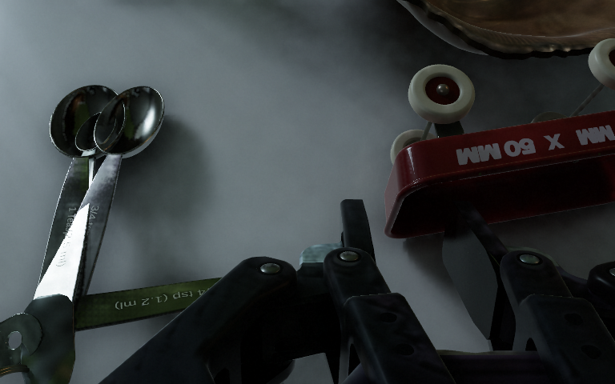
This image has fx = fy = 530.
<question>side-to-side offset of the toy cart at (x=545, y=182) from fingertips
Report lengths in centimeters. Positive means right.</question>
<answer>6.2</answer>
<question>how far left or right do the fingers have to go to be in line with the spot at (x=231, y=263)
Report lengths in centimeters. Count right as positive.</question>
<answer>-5.9</answer>
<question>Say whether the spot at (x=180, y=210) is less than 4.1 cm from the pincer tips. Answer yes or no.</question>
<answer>No.</answer>
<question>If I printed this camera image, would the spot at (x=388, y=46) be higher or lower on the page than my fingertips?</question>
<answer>Higher.</answer>
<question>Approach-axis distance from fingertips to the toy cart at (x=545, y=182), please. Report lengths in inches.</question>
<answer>1.6</answer>
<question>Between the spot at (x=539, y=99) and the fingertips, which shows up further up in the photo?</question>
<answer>The spot at (x=539, y=99).</answer>
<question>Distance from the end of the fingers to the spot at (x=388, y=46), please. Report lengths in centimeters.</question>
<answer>12.7</answer>
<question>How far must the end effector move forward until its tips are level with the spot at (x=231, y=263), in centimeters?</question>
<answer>2.0</answer>
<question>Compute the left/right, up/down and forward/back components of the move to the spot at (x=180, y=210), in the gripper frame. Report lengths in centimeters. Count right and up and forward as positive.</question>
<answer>[-8.1, -1.2, 4.1]</answer>
